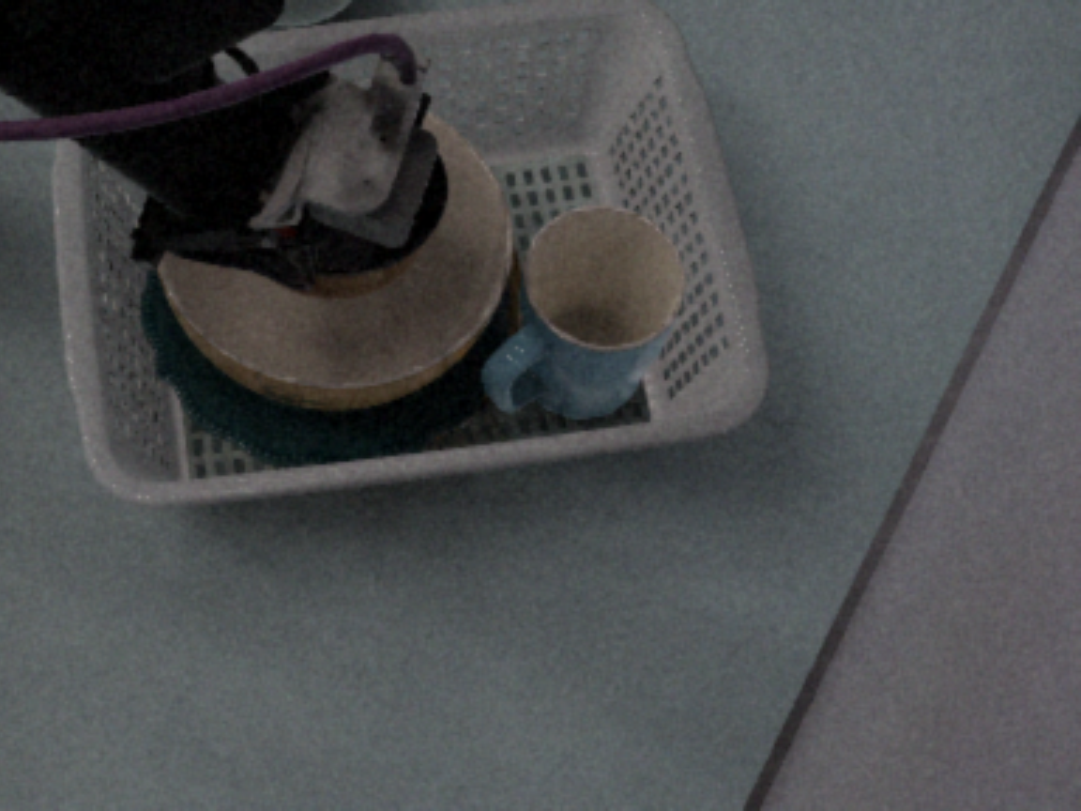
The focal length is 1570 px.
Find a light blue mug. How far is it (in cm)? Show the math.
Pixel: (595, 361)
Endpoints: (518, 292), (661, 346)
Span in the image = √((661 - 518)² + (346 - 292)²) = 153 px
Physical span ≈ 7.8 cm
Depth = focal length × physical span / span in the image = 1570 × 7.8 / 153 = 80.0 cm
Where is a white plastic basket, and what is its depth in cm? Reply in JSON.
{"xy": [660, 46], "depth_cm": 87.3}
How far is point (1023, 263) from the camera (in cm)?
94.9
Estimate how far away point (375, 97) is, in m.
0.590
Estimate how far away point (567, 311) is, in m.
0.907
